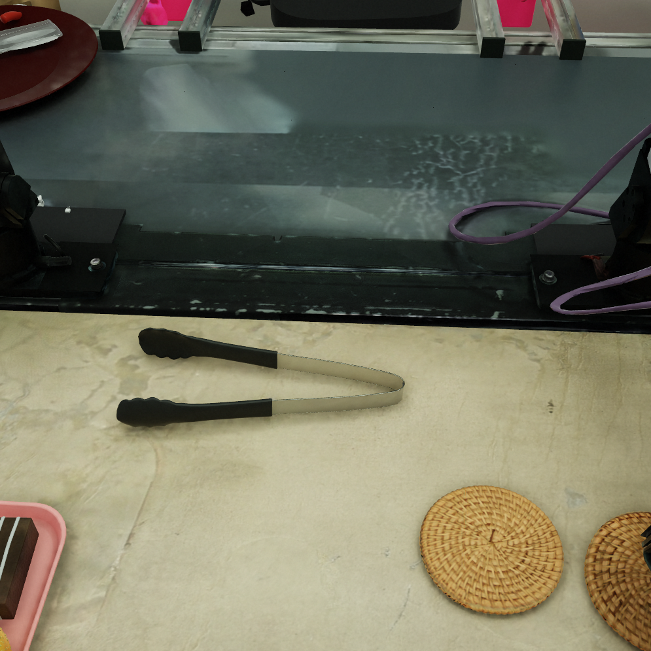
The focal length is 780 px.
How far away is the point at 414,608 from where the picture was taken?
53.2 cm

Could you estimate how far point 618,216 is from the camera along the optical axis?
68.2cm

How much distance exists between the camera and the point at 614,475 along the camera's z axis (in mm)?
606

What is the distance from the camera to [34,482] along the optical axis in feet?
1.989

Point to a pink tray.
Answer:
[37,572]

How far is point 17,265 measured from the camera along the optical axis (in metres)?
0.737

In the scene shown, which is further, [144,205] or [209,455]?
[144,205]

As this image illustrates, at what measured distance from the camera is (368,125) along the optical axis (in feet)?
3.146

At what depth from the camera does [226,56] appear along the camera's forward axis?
3.573ft

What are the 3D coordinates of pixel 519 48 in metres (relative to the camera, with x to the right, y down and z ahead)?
(0.275, -0.393, 1.101)

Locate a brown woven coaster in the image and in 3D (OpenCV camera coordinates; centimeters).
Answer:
(521,563), at (13.8, 16.7, 54.6)

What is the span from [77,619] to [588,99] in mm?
848

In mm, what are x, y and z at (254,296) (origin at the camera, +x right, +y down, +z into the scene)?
(-68, -28, 749)

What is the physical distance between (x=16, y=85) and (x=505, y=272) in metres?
0.694

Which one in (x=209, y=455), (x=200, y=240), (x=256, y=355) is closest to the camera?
(x=209, y=455)

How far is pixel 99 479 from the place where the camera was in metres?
0.607

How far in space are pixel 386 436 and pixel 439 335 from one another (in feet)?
0.413

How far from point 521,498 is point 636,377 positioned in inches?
6.95

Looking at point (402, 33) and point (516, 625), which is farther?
point (402, 33)
